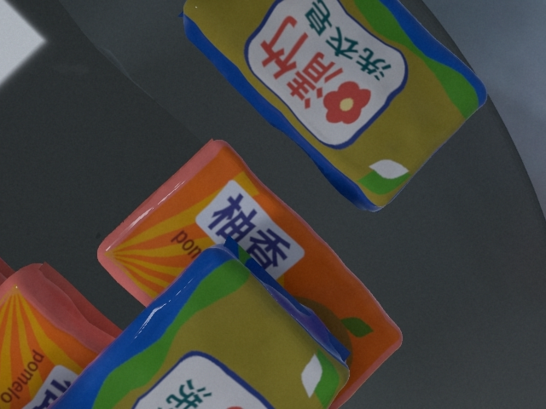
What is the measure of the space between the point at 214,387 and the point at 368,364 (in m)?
0.067

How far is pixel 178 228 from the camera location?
0.742 ft

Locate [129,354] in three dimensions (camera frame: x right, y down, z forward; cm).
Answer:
(-4.5, 4.7, 19.1)

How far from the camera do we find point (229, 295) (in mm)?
195

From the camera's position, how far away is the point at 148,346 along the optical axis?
7.54 inches

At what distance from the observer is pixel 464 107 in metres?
0.237

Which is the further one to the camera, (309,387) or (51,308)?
(51,308)

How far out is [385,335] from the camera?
9.15 inches

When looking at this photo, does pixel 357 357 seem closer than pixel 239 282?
No

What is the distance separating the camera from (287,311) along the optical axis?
201mm

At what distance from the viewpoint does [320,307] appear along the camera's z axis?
23.1cm

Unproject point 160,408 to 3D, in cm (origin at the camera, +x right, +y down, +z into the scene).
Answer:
(-3.5, 6.5, 19.3)

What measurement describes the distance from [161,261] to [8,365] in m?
0.066

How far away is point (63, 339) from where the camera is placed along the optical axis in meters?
0.222

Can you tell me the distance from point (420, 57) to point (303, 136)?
0.054 m

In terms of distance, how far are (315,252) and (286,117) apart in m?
0.053
